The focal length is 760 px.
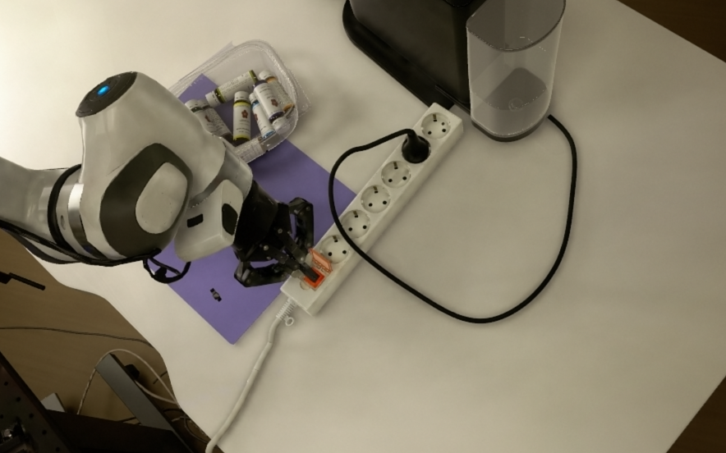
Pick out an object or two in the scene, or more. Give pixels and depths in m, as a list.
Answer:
- clear water tank (505,34): 0.803 m
- white power strip (402,183): 0.994 m
- black power cord (338,222): 0.940 m
- power cable (271,344): 0.971 m

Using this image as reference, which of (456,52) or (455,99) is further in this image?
(455,99)

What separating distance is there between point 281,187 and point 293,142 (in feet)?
0.229

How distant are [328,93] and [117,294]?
0.408 metres

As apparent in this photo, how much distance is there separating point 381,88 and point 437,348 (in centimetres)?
37.6

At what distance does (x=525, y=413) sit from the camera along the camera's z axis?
899mm

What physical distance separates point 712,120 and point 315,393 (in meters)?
0.612

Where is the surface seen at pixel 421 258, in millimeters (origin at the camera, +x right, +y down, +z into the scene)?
(76, 42, 981)

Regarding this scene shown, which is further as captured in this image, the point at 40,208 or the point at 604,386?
the point at 604,386

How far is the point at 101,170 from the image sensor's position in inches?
26.99

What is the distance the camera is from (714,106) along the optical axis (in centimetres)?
98.2

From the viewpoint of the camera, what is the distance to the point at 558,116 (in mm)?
1013

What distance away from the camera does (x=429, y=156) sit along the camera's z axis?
0.982 meters

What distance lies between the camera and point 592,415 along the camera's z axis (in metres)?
0.886

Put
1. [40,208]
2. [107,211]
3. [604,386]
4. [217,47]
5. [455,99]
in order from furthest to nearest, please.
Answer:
[217,47] → [455,99] → [604,386] → [40,208] → [107,211]

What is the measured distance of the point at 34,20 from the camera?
1.216 meters

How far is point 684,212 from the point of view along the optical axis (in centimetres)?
94.5

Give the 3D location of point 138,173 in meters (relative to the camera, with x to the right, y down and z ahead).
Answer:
(-0.205, -0.048, 0.687)
